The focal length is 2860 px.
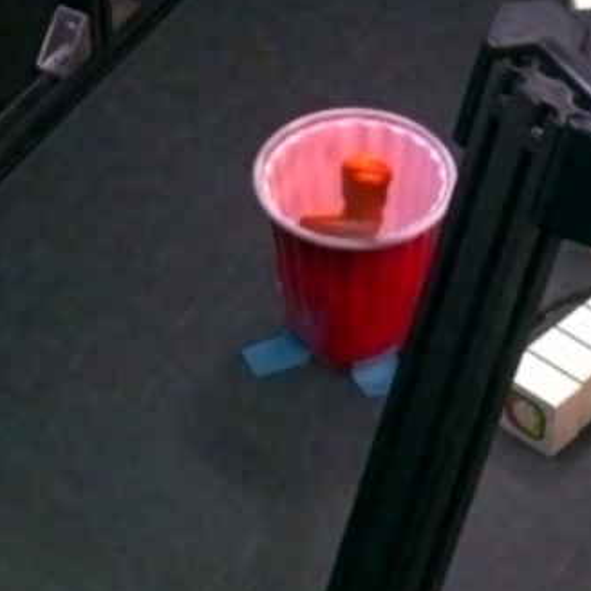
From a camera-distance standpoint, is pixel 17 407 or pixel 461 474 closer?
pixel 461 474

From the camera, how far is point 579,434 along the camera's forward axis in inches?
57.62

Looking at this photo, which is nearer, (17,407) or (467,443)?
(467,443)

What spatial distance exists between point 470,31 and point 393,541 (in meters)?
0.70

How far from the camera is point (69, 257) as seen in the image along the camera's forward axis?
5.133ft

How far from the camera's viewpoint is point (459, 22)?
1.71 metres

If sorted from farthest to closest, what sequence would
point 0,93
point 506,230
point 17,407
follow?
point 0,93, point 17,407, point 506,230

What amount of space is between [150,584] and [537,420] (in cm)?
21.3

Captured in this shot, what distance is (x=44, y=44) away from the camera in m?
1.65

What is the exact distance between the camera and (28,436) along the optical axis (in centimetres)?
146.7

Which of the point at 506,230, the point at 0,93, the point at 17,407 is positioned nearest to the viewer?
the point at 506,230

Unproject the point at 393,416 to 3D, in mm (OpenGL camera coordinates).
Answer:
(35, -44, -1038)

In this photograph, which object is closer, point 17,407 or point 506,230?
point 506,230

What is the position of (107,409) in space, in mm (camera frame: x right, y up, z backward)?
(-97, -59, -1480)

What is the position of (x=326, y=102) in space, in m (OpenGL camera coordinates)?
(0.018, 0.112, -1.659)

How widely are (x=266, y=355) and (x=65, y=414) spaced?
0.11 metres

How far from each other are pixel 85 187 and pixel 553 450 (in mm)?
326

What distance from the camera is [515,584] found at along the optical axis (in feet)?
4.56

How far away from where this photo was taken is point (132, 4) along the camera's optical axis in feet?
5.52

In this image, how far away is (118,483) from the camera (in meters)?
1.44

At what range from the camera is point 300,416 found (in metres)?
1.48

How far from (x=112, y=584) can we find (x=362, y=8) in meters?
0.47

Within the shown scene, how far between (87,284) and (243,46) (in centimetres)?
22.1
